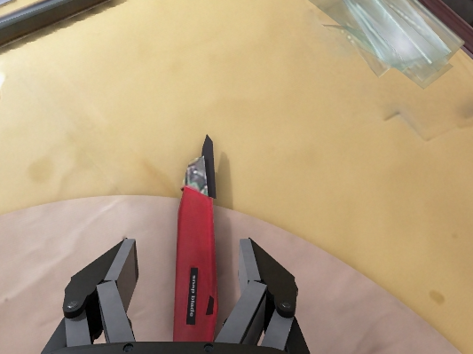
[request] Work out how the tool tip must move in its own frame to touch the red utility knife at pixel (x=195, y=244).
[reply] Using the gripper's own axes, the move from the fingertips to the red utility knife at pixel (x=195, y=244) is 0.2 cm right, 2.0 cm down and 4.2 cm forward.
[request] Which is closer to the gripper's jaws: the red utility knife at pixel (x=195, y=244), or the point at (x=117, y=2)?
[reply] The hand is nearer to either the red utility knife at pixel (x=195, y=244) or the point at (x=117, y=2), and that one is the red utility knife at pixel (x=195, y=244).
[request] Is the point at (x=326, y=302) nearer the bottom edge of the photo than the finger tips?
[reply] Yes.
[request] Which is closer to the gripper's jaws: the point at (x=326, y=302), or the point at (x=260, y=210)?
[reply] The hand is nearer to either the point at (x=326, y=302) or the point at (x=260, y=210), and that one is the point at (x=260, y=210).
